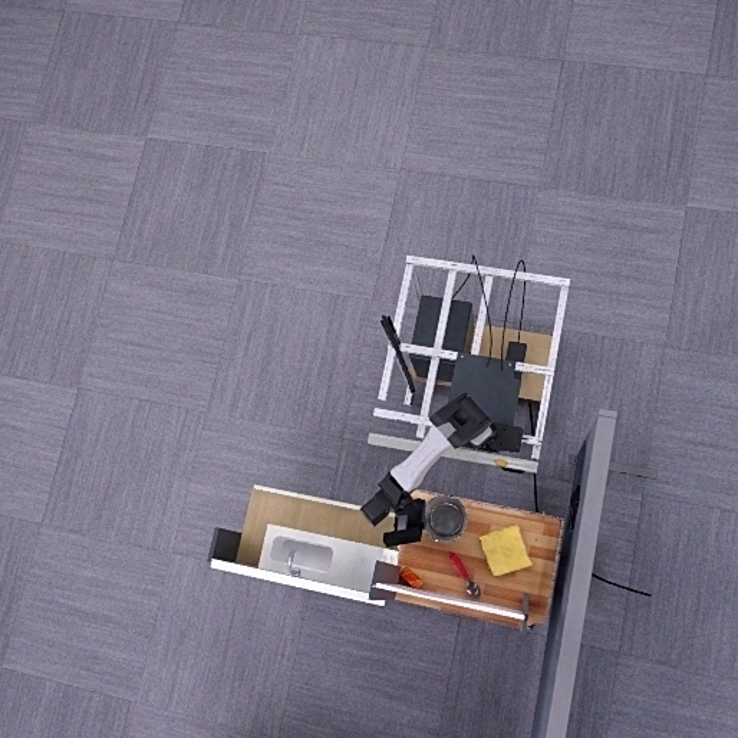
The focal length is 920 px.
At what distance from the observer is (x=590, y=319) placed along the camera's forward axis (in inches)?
123.03

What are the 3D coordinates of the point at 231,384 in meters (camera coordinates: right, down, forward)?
(-0.486, 0.053, 3.255)

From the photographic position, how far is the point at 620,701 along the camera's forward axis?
283.1cm

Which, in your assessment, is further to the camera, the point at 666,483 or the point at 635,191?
the point at 635,191

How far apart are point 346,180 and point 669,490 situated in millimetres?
1558

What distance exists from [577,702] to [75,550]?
1.75 m

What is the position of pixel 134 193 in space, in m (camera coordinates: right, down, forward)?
(-0.891, -0.667, 3.491)

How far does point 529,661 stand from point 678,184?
5.503ft

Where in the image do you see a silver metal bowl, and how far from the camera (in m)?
(442,523), 2.407 m

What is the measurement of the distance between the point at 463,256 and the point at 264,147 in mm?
867

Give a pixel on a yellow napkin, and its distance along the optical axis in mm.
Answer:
(500, 550), 2397 mm

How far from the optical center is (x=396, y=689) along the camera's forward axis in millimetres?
2932

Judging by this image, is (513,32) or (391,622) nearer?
(391,622)

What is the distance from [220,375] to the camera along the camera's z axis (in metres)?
3.27

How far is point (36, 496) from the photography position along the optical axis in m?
3.26

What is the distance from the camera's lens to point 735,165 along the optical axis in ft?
10.43

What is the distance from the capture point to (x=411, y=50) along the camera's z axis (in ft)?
11.36

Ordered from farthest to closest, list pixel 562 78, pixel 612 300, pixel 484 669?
pixel 562 78, pixel 612 300, pixel 484 669

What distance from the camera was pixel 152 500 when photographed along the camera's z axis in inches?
125.84
